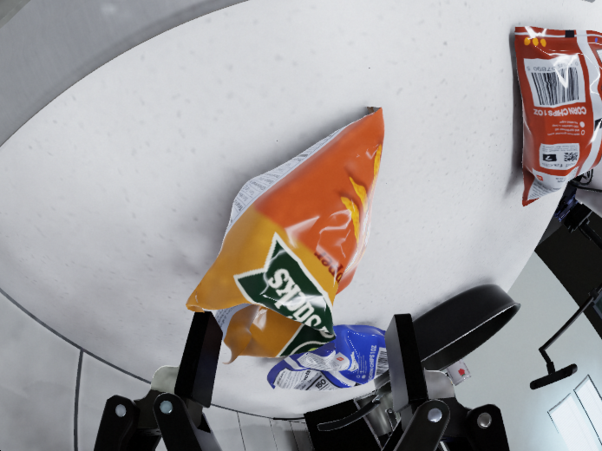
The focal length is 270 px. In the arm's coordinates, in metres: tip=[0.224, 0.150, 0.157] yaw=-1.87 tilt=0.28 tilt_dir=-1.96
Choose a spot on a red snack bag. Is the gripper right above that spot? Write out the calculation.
Red snack bag: pixel (559, 131)
Where the gripper would land: (277, 221)
Gap right in the image ≈ 0.191 m
Gap up in the image ≈ 0.063 m
Image right, in the arm's axes = (cos(yaw), sin(yaw)) = (cos(-1.87), sin(-1.87)) = (-0.295, -0.956)
Image up, in the arm's axes = (-sin(yaw), cos(yaw)) = (0.956, -0.295)
Move = gap right × image right + gap up × image up = 0.191 × (-0.295, -0.956) + 0.063 × (0.956, -0.295) = (0.004, -0.201) m
New position = tip + move = (0.224, 0.150) + (0.004, -0.201) = (0.228, -0.051) m
Length of the move = √(0.004² + (-0.201)²) = 0.201 m
Lined up (within 0.02 m)? 0.201 ≥ 0.02, so no
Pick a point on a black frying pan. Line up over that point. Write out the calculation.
Black frying pan: pixel (447, 330)
Where the gripper would land: (277, 221)
Gap right in the image ≈ 0.181 m
Gap up in the image ≈ -0.194 m
Image right, in the arm's axes = (cos(yaw), sin(yaw)) = (cos(-1.87), sin(-1.87)) = (-0.295, -0.956)
Image up, in the arm's axes = (-sin(yaw), cos(yaw)) = (0.956, -0.295)
Move = gap right × image right + gap up × image up = 0.181 × (-0.295, -0.956) + (-0.194) × (0.956, -0.295) = (-0.239, -0.116) m
New position = tip + move = (0.224, 0.150) + (-0.239, -0.116) = (-0.015, 0.034) m
Length of the move = √((-0.239)² + (-0.116)²) = 0.266 m
Already lined up (within 0.02 m)? 0.266 ≥ 0.02, so no
